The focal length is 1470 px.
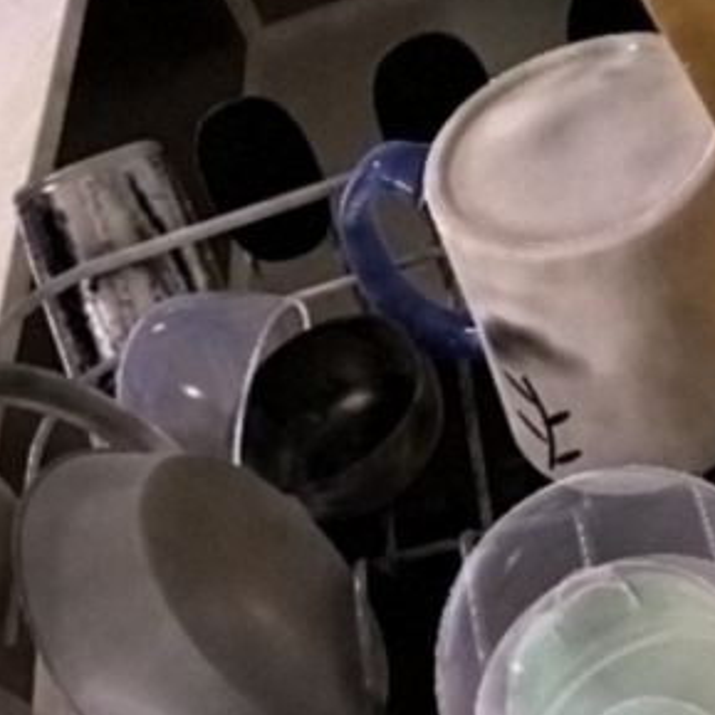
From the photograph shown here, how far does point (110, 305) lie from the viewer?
0.491 metres

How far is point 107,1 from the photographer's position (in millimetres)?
949

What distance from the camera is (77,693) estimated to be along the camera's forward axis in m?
0.330

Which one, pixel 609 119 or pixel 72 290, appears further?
pixel 72 290

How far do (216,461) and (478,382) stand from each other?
0.169 meters

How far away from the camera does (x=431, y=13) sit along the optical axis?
116.9 cm

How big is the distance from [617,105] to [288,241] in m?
0.142

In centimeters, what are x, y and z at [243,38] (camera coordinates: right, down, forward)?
(-9.3, -25.6, 121.2)

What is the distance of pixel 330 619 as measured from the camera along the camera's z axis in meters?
0.385

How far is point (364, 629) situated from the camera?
37.7 centimetres

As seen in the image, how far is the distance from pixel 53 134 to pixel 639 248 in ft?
1.711

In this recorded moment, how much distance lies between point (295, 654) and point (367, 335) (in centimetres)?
13.4

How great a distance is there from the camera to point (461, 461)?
1.697ft

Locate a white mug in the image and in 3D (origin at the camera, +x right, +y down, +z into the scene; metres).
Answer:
(617,320), at (0.063, -0.009, 0.368)

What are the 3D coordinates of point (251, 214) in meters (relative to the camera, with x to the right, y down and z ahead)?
(-0.033, -0.044, 0.458)

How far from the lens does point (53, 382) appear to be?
416 mm
